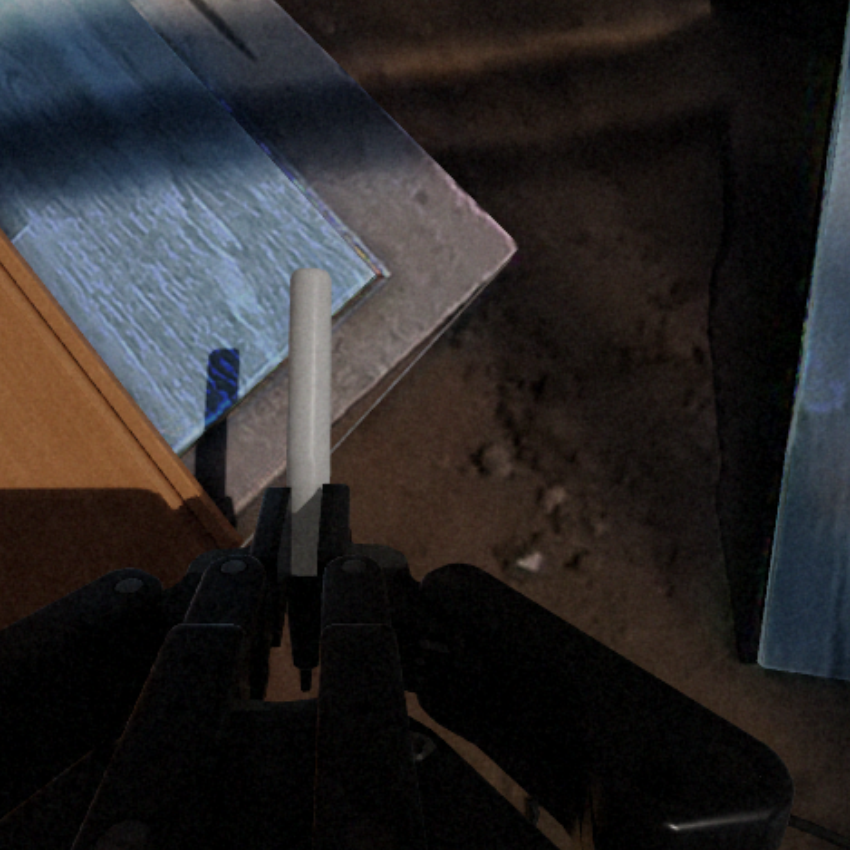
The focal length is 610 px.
(1) Sideways, where's the black cable at pixel 800,821 compared to the fingertips? Reply in plain English.
Solution: 21.0 centimetres to the right or so.
(2) what's the forward distance to the black cable at pixel 800,821 from the fingertips along the gripper's axis
Reply in plain English.
Solution: Estimated 5.9 centimetres.
(3) wrist view, how much up or down to line the jaws with the black cable at pixel 800,821? Reply in plain English.
Solution: Target offset 17.8 centimetres down.
